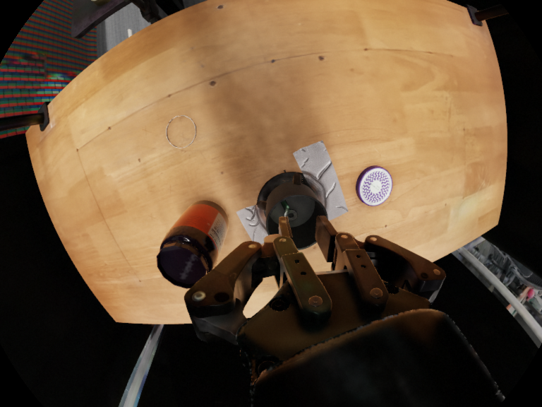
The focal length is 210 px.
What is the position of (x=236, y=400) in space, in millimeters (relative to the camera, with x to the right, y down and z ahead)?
(-98, 552, 397)

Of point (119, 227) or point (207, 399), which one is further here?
point (207, 399)

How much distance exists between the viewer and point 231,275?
9.2 centimetres

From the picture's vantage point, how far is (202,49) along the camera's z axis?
0.24 m

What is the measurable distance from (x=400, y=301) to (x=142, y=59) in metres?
0.41

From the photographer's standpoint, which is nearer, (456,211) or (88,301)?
(456,211)

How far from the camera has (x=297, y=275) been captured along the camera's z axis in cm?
8.6

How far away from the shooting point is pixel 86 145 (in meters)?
0.27

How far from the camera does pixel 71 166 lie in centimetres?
28.4

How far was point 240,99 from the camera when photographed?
0.876 feet

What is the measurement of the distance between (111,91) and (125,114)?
0.06 meters

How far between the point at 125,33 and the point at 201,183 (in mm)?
1446

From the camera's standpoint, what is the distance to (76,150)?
0.27 m

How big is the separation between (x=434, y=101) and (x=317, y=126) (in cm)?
23.5

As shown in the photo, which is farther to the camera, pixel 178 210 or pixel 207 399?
pixel 207 399

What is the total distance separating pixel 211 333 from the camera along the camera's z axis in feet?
0.26

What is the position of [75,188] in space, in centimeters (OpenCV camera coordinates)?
(-40.2, -3.1, 30.0)
